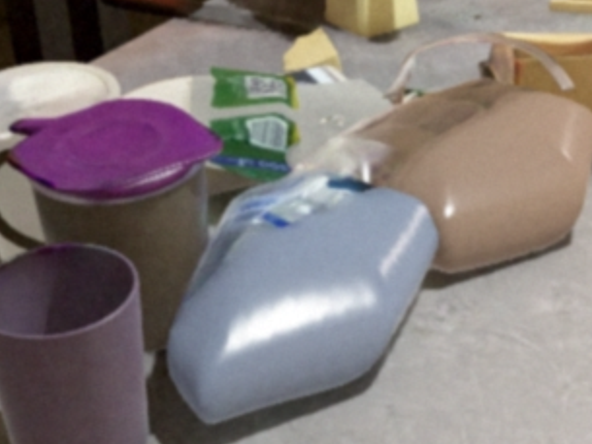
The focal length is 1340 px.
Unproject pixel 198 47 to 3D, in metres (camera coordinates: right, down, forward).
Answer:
(-0.093, -0.167, 1.274)

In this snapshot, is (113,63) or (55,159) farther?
(113,63)

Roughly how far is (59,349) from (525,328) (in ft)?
1.031

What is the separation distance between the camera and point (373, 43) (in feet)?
4.113

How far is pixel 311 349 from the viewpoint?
0.784 m

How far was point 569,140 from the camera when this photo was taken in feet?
3.142

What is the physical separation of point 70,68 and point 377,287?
296 mm

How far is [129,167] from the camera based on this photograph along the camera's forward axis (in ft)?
2.636

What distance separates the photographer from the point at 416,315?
878 millimetres

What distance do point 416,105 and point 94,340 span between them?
14.95 inches

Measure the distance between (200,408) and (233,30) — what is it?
2.038 feet

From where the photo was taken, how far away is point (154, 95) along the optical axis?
1.098m

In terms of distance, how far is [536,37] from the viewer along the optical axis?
1.123m

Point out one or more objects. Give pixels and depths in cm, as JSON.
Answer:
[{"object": "purple cup", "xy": [82, 349], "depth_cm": 70.0}, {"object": "light blue packet", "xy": [278, 334], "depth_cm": 78.1}, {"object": "brownish plastic bag", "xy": [474, 179], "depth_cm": 91.1}]

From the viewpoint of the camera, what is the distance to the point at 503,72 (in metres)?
1.134

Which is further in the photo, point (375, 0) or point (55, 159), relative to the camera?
point (375, 0)

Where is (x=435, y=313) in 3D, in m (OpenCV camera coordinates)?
(0.090, 0.059, 0.879)
